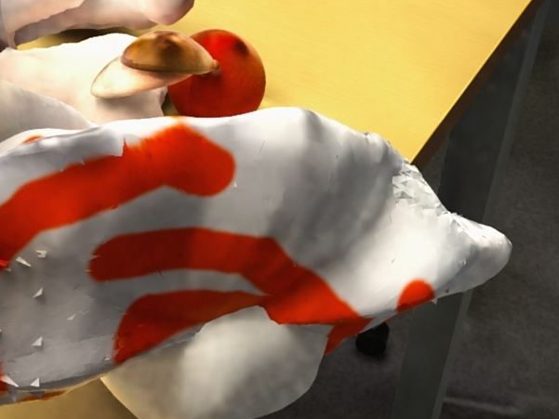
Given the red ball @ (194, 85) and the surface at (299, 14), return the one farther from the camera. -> The surface at (299, 14)
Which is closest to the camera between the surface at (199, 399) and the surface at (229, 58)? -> The surface at (199, 399)
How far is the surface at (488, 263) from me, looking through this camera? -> 53.9 cm
